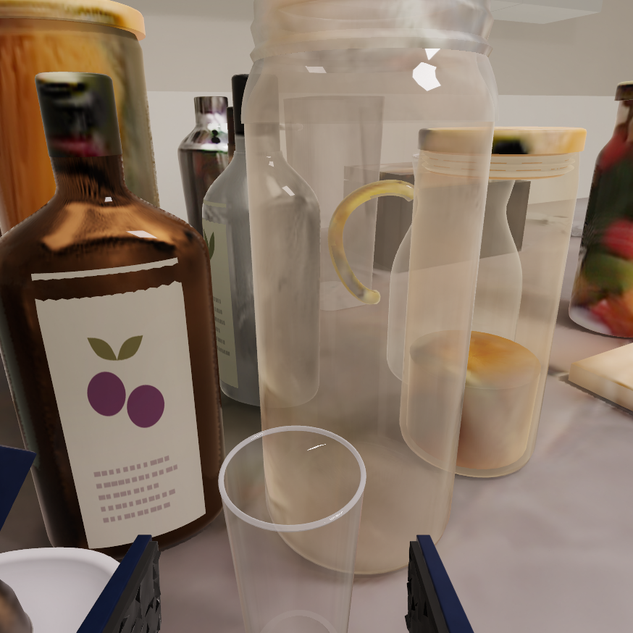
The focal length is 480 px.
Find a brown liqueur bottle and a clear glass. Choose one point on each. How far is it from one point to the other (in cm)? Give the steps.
Brown liqueur bottle: pixel (116, 287), depth ≈ 19.6 cm
Clear glass: pixel (290, 537), depth ≈ 13.1 cm
Offset in the image plane ≈ 10.1 cm
Depth offset = 19.6 - 13.1 = 6.5 cm
Distance = √(offset in the image plane² + depth offset²) = √(10.1² + 6.5²) = 12.0 cm
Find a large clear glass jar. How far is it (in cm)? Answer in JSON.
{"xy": [331, 215], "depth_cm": 17.4}
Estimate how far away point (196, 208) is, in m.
0.54
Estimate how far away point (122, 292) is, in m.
0.20
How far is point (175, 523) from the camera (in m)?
0.24
